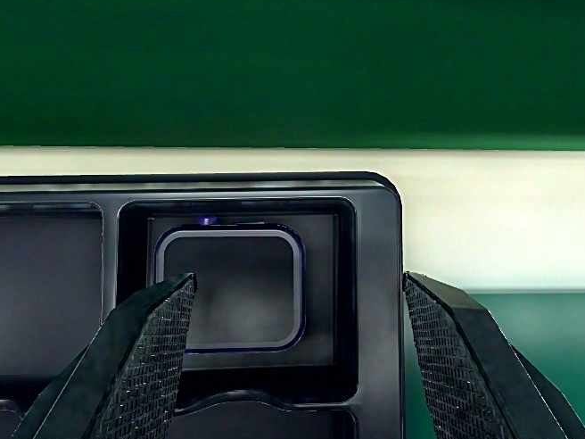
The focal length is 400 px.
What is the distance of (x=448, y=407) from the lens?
74 mm

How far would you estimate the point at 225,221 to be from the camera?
13.3 cm

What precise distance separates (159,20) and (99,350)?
0.392ft

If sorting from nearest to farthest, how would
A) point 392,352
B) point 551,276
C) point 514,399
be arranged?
point 514,399, point 392,352, point 551,276

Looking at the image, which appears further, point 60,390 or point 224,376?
point 224,376

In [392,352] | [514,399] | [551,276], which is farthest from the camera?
[551,276]

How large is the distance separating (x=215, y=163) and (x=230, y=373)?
0.070 meters

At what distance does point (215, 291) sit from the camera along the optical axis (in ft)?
0.398

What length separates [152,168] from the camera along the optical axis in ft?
0.447

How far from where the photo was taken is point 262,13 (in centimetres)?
14.1

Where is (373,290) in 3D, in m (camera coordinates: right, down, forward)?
(0.023, 0.020, 0.116)

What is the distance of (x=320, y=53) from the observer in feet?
0.465

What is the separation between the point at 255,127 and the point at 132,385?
96 millimetres

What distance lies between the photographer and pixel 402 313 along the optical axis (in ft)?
0.448

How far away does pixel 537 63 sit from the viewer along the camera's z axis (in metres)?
0.144

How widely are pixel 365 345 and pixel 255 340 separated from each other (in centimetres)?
3.2

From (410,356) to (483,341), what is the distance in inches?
3.06

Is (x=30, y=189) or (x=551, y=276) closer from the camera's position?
(x=30, y=189)

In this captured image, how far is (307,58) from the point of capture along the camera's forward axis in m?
0.142

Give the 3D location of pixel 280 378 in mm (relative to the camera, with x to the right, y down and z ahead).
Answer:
(-4, 50, 129)

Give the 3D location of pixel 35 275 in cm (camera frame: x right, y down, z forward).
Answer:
(-8.3, 1.8, 13.1)

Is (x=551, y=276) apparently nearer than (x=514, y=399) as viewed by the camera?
No

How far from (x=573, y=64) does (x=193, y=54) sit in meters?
0.141
